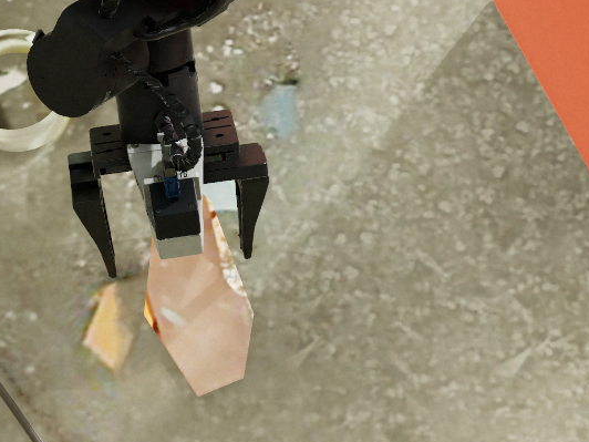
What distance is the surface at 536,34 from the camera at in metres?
1.57

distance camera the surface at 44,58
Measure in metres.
1.40

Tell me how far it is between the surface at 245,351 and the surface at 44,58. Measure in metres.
0.27

